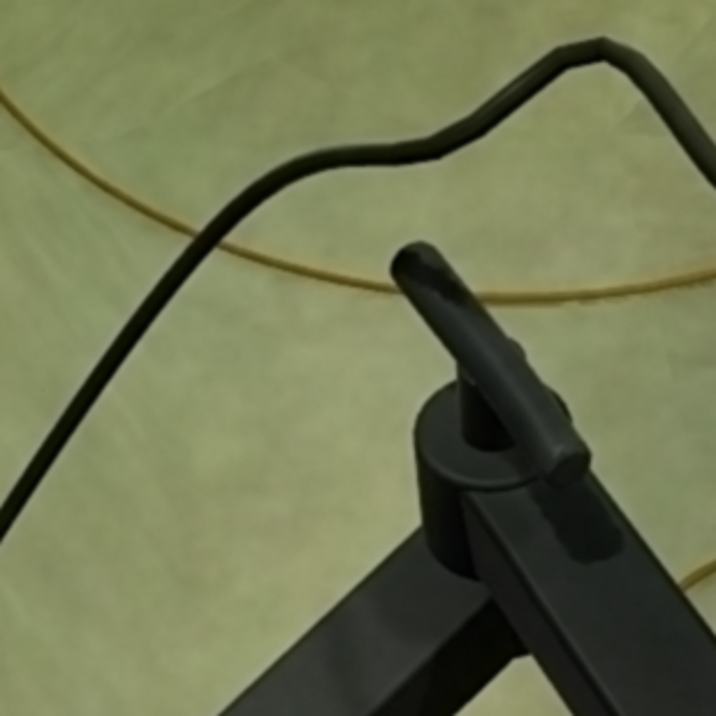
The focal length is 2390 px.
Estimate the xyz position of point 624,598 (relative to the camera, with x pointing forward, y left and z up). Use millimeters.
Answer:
(362, -40, -36)

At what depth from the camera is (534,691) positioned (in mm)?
1787

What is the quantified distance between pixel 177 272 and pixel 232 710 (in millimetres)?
80

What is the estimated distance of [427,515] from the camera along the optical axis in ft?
1.289

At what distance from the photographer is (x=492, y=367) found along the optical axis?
1.202ft

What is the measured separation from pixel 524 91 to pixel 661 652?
0.278 feet

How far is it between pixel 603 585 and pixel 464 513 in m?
0.029

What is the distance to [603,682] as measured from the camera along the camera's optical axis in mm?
354

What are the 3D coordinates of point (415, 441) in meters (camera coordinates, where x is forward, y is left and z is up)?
(0.386, -0.009, -0.013)

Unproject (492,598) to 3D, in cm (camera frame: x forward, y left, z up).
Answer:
(39.3, -2.2, -3.9)

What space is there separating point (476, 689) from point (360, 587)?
0.027m

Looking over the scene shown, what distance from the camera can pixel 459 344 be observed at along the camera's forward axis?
372 millimetres

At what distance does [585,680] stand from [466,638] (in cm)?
3.9

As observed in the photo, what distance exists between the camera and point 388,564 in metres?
0.400

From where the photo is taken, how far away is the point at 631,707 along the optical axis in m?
0.351

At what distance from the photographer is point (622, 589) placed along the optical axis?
0.363 m

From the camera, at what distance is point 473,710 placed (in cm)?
178.3
